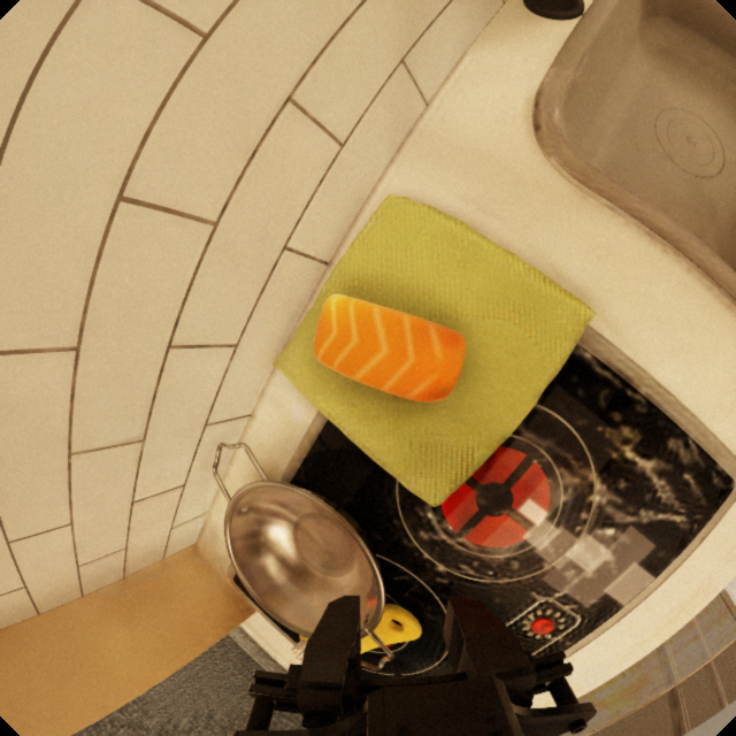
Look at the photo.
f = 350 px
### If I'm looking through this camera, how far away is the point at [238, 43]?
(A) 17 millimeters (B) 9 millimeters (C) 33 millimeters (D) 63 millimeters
(D) 63 millimeters

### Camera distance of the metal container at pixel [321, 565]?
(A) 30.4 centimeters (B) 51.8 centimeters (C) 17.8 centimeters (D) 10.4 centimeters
(C) 17.8 centimeters

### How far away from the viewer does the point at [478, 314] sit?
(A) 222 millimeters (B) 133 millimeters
(B) 133 millimeters

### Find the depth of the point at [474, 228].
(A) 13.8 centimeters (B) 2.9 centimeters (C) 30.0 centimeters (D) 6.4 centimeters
(A) 13.8 centimeters

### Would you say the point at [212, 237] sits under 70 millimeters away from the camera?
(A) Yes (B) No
(B) No

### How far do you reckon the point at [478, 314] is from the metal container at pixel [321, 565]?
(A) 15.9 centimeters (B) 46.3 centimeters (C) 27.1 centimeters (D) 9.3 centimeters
(A) 15.9 centimeters

